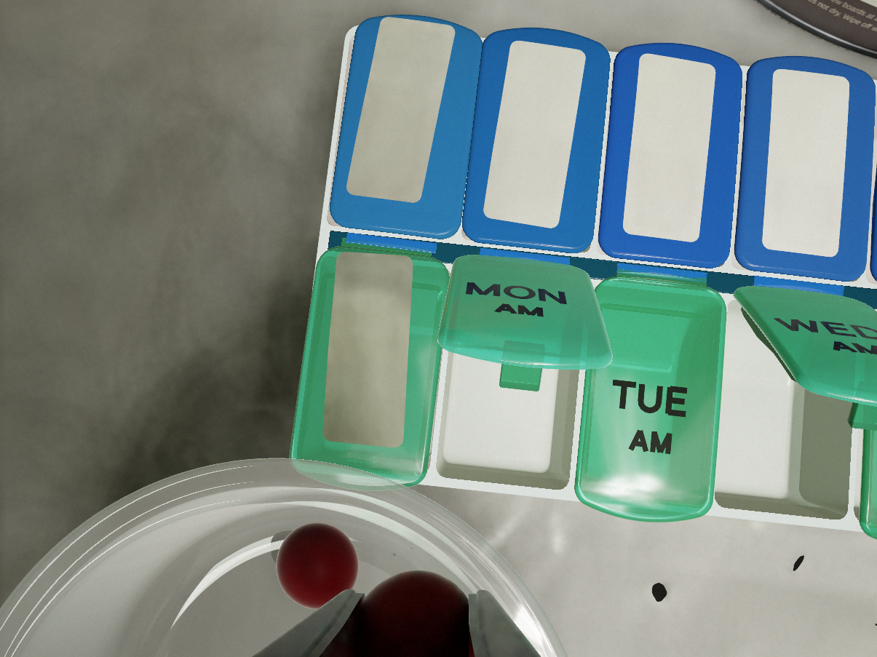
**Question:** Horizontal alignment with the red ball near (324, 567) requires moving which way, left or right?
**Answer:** Left

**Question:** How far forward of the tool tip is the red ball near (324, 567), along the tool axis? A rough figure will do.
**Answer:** 0.03 m

